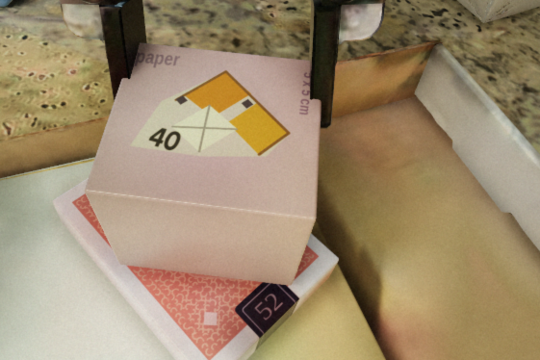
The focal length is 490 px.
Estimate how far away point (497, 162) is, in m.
0.25
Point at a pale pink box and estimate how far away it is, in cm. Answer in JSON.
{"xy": [195, 182], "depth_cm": 13.1}
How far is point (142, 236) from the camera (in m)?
0.15
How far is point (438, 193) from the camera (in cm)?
25.6
